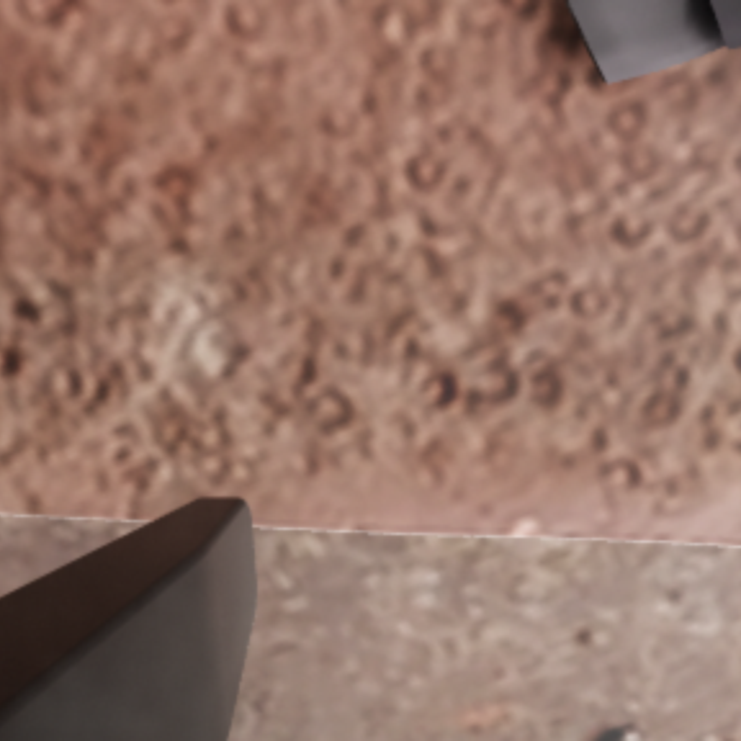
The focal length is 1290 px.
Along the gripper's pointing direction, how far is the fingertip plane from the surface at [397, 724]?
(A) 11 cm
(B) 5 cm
B
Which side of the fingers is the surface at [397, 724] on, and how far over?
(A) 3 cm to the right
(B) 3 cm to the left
B
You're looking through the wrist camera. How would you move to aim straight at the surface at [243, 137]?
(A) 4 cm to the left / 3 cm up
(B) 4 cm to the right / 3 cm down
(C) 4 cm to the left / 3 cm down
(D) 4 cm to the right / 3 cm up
A
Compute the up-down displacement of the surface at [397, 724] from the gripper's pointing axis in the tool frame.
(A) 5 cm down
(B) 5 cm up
A
